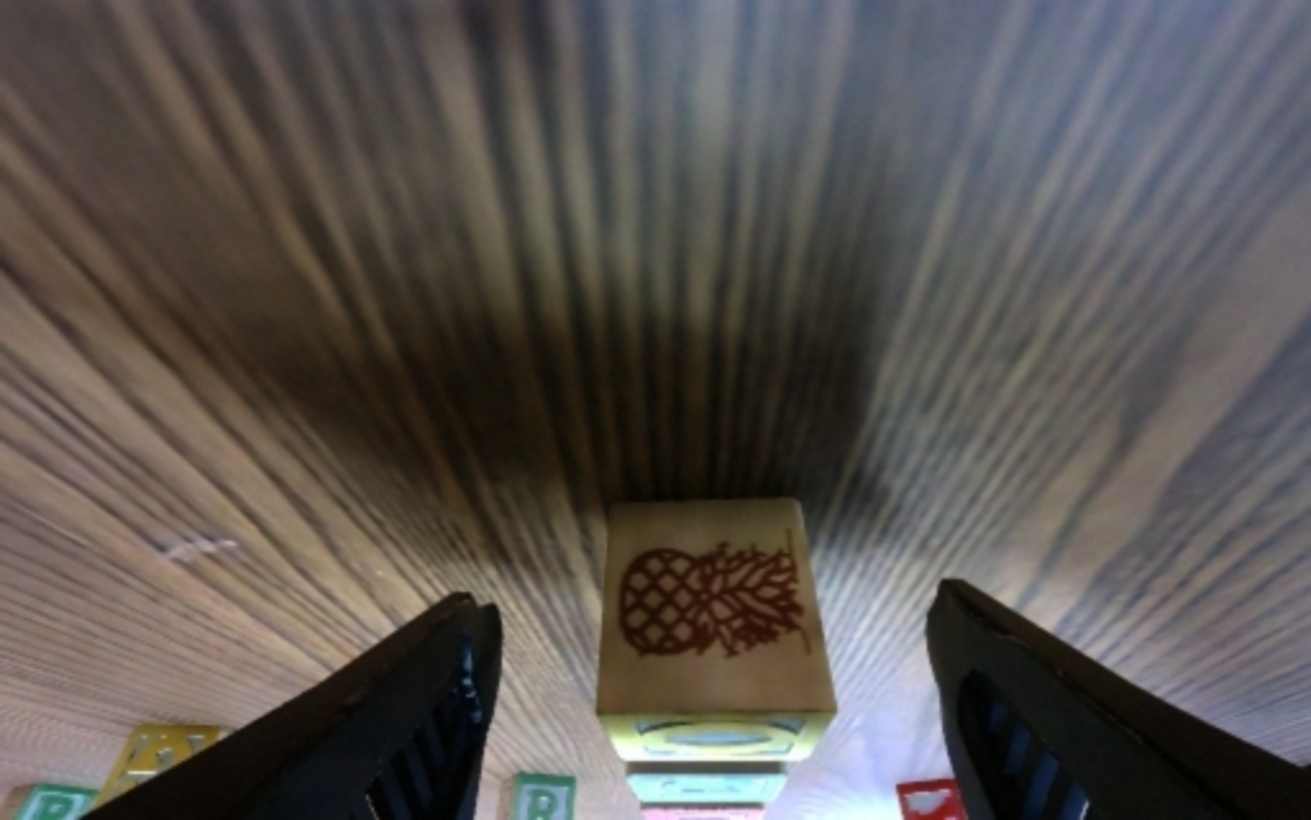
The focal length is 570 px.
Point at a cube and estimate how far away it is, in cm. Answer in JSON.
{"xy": [720, 680], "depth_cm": 7.1}
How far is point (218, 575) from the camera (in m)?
0.11
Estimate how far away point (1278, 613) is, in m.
0.12
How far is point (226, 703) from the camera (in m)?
0.18
